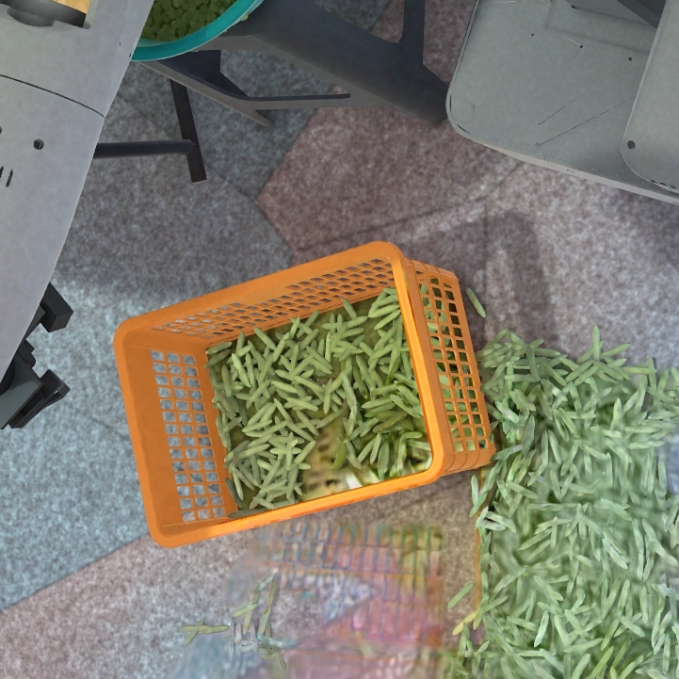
* **farther target (the teal basin at pixel x=144, y=46, the orange plastic basket at pixel x=137, y=393):** The orange plastic basket
* **viewer distance to the spot at x=523, y=615:** 2.68 m
* **camera depth of the spot at x=638, y=670:** 2.60 m
* **the spot at x=191, y=396 z-depth:** 2.92 m
* **the stray pods at pixel x=261, y=647 farther than the stool at pixel x=308, y=27 by:** 0.45 m
* **depth of the spot at x=323, y=526:** 2.82 m
* **the spot at x=566, y=610 distance from viewpoint:** 2.64 m
